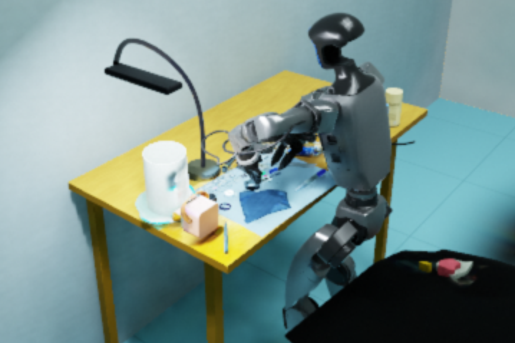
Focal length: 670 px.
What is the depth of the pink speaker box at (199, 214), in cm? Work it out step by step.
Actual span ≈ 13.0 cm
Edge pixels: (199, 190), (199, 238)
Apparent span = 238 - 190 = 48 px
Depth = focal length × actual span / apparent span = 670 × 13.0 / 48 = 181.5 cm
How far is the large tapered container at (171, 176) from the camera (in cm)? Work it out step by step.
Actual span ≈ 11.5 cm
Edge pixels: (145, 179), (187, 175)
Apparent span = √((187 - 145)² + (179 - 175)²) = 42 px
Depth = focal length × actual span / apparent span = 670 × 11.5 / 42 = 183.5 cm
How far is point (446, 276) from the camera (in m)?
2.039
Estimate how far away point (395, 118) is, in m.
2.264
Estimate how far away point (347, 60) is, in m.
1.770
